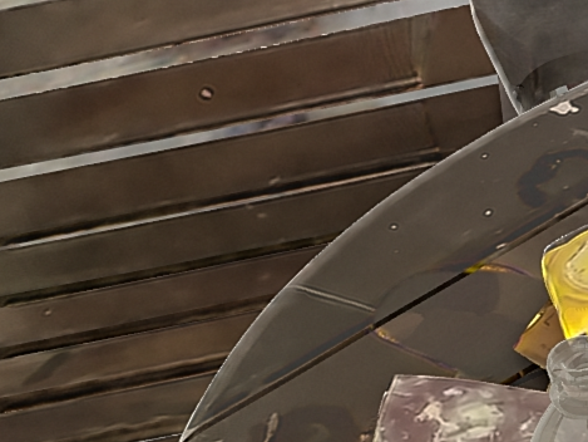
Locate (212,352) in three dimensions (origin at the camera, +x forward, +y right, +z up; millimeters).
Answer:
(3172, -53, -85)

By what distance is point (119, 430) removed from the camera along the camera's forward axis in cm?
311.9

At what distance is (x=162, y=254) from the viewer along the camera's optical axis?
10.794 ft

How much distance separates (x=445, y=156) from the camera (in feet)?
10.840

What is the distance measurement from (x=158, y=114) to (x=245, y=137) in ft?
0.223

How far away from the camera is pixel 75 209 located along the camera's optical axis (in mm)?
3344

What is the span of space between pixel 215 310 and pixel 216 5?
0.843 feet

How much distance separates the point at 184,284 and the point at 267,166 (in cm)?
12.3

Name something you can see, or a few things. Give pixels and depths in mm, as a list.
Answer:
- lounge chair [112, 377]: 3177 mm

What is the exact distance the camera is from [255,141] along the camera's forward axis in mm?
3342

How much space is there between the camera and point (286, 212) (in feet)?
10.795

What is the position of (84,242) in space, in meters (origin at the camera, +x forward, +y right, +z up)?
(3.318, -0.142, -0.015)

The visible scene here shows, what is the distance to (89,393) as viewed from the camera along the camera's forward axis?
3.183 m

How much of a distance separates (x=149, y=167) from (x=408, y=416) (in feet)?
2.723

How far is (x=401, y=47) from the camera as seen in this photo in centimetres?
334.7
